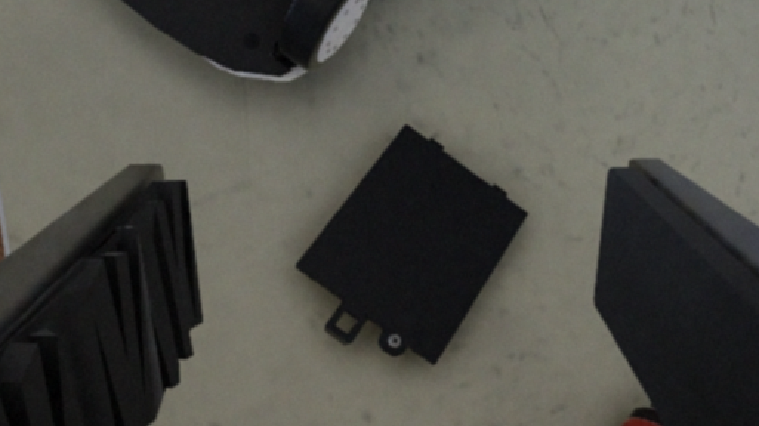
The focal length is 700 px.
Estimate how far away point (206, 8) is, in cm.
17.8
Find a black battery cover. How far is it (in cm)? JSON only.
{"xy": [437, 230], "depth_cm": 19.5}
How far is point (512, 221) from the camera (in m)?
0.20
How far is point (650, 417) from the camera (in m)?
0.19
